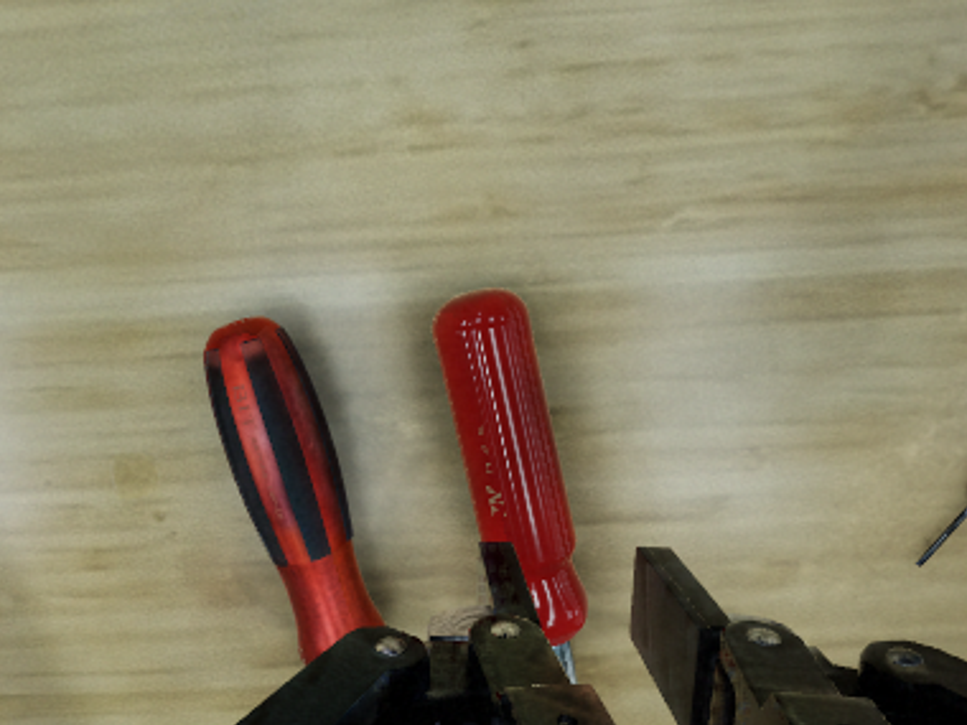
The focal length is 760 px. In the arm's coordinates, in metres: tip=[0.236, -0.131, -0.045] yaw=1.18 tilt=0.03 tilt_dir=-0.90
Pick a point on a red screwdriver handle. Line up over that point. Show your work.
Red screwdriver handle: pixel (245, 393)
Where the gripper would land: (535, 506)
Offset right in the image ≈ -0.081 m
Offset up in the image ≈ 0.031 m
Image right, in the arm's axes = (cos(yaw), sin(yaw)) = (cos(1.18), sin(1.18)) = (0.381, 0.925)
Image up, in the arm's axes = (-sin(yaw), cos(yaw)) = (-0.925, 0.381)
Move = offset right × image right + offset up × image up = -0.081 × (0.381, 0.925) + 0.031 × (-0.925, 0.381) = (-0.060, -0.063) m
Goal = tip + move = (0.236, -0.131) + (-0.060, -0.063) = (0.176, -0.194) m
Distance to move = √((-0.060)² + (-0.063)²) = 0.087 m
Lined up to begin with (within 0.02 m)? 0.087 ≥ 0.02, so no
